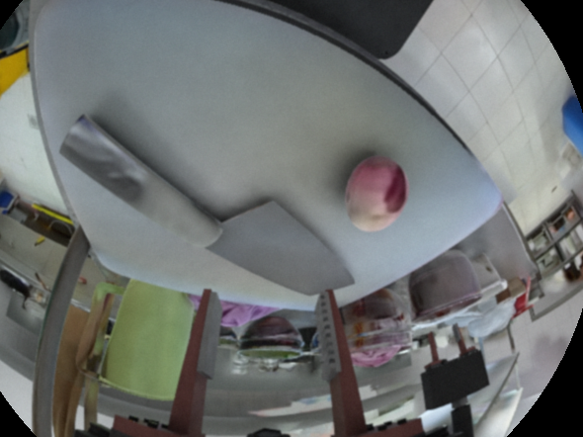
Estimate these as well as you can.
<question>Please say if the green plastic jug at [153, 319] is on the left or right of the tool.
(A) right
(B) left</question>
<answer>(B)</answer>
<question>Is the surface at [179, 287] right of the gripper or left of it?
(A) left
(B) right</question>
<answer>(A)</answer>
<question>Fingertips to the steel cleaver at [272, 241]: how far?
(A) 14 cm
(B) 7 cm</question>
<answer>(B)</answer>
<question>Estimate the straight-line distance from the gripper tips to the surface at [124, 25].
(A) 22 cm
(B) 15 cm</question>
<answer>(B)</answer>
